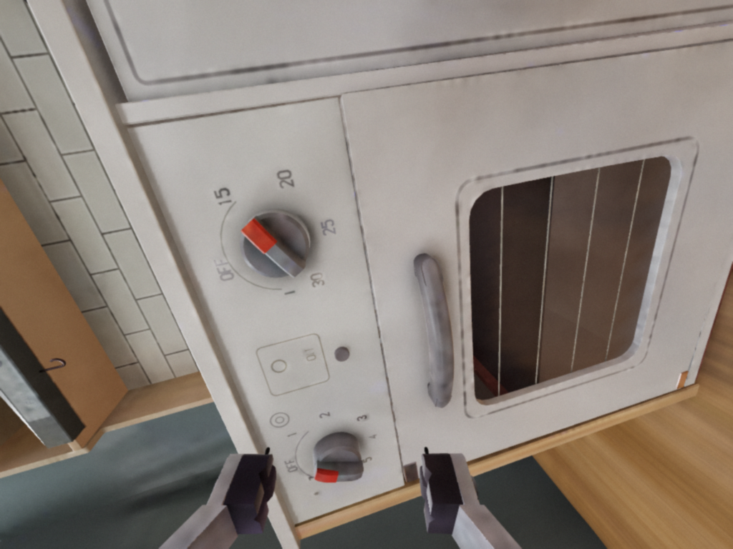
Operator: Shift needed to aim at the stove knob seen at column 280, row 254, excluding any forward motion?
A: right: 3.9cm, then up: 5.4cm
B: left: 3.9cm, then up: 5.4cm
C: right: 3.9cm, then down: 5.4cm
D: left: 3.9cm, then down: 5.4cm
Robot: B
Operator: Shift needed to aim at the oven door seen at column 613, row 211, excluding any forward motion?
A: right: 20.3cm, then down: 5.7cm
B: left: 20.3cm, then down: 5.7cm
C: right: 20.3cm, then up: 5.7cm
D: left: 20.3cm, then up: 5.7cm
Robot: C
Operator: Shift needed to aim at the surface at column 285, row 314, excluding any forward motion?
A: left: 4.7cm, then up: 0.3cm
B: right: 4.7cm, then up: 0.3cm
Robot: A
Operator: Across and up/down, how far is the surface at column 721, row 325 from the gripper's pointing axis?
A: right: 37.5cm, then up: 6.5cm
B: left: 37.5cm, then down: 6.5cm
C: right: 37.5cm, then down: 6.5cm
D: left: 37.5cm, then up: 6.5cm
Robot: C
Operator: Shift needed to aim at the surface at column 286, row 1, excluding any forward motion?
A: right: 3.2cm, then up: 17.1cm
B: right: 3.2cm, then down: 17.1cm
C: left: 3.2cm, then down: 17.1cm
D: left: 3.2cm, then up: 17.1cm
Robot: D
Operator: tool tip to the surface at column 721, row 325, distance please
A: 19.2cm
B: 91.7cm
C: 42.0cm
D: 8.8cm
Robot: C
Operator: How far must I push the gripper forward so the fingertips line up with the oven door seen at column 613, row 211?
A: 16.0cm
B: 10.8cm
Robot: A
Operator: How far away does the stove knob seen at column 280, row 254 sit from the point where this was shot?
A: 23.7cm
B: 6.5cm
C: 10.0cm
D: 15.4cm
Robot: D
